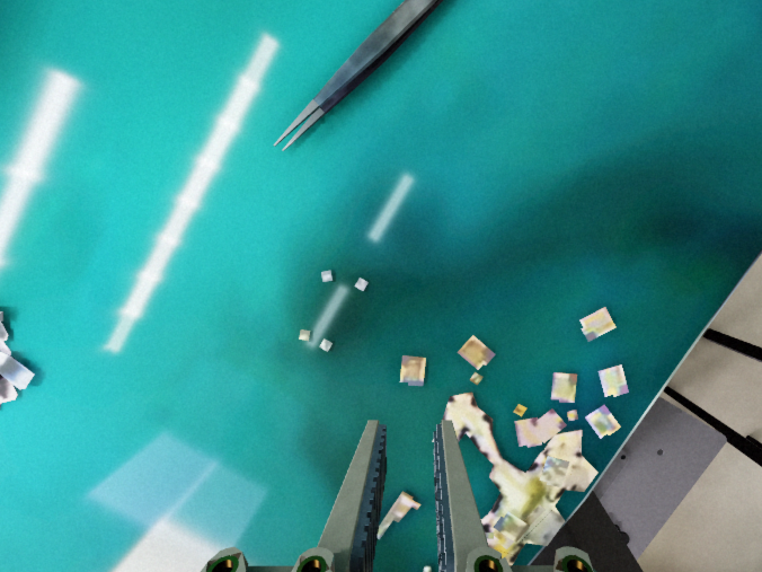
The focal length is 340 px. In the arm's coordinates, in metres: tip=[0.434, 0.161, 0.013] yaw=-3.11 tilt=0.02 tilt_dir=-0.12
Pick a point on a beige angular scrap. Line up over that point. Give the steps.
Beige angular scrap: pixel (404, 502)
Where the gripper would land: (413, 402)
Offset right in the image ≈ -0.005 m
Offset up in the image ≈ -0.051 m
Image right, in the arm's axes = (cos(yaw), sin(yaw)) = (cos(-3.11), sin(-3.11)) = (-1.000, -0.032)
Image up, in the arm's axes = (-sin(yaw), cos(yaw)) = (0.032, -1.000)
Move = offset right × image right + offset up × image up = -0.005 × (-1.000, -0.032) + (-0.051) × (0.032, -1.000) = (0.003, 0.051) m
Target = tip + move = (0.434, 0.161) + (0.003, 0.051) = (0.437, 0.212) m
Distance to move = √(0.003² + 0.051²) = 0.051 m
Lined up to begin with (within 0.02 m)? 0.051 ≥ 0.02, so no
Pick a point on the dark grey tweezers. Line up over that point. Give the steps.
Dark grey tweezers: pixel (370, 47)
Where the gripper would land: (413, 402)
Offset right in the image ≈ -0.017 m
Offset up in the image ≈ 0.158 m
Image right, in the arm's axes = (cos(yaw), sin(yaw)) = (cos(-3.11), sin(-3.11)) = (-1.000, -0.032)
Image up, in the arm's axes = (-sin(yaw), cos(yaw)) = (0.032, -1.000)
Move = offset right × image right + offset up × image up = -0.017 × (-1.000, -0.032) + 0.158 × (0.032, -1.000) = (0.022, -0.157) m
Target = tip + move = (0.434, 0.161) + (0.022, -0.157) = (0.456, 0.004) m
Distance to move = √(0.022² + (-0.157)²) = 0.159 m
Lined up to begin with (within 0.02 m)? 0.159 ≥ 0.02, so no
